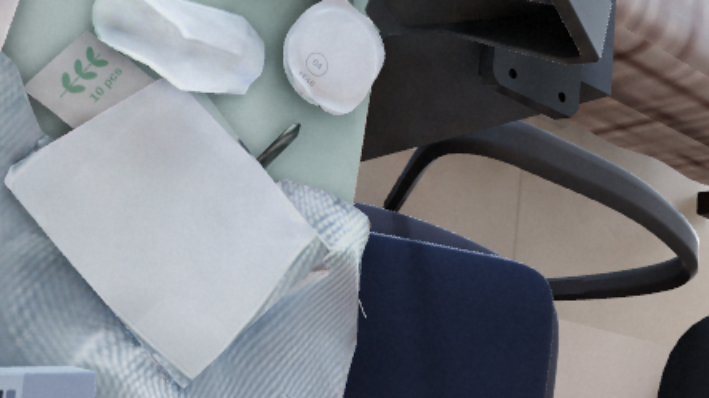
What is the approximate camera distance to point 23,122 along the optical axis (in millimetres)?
310

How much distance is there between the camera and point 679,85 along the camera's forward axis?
1092mm

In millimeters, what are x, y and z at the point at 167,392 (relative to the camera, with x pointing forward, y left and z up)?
(327, 81, -84)

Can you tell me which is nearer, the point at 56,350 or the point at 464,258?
the point at 56,350

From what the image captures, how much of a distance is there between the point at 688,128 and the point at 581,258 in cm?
45.3

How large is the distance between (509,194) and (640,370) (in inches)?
21.19

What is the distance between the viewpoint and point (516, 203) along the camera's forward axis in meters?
1.52

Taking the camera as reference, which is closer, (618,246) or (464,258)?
(464,258)

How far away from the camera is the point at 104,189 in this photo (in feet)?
1.06

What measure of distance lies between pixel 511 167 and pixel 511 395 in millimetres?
797

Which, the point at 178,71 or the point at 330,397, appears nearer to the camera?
the point at 178,71

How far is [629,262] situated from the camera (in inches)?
67.31

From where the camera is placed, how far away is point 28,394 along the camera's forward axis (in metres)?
0.26

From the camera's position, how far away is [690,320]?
1.81 meters

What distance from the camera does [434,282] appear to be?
75.9 cm

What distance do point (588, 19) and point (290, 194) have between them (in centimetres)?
22.4

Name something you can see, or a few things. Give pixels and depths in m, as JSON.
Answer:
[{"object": "white tissue", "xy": [231, 48], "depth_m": 0.365}, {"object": "white paper sheet", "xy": [191, 219], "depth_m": 0.345}, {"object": "small printed packet", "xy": [96, 71], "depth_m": 0.331}, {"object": "white round case", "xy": [316, 53], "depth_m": 0.377}]

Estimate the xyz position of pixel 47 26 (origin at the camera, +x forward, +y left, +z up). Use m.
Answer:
(0.326, 0.138, 0.077)
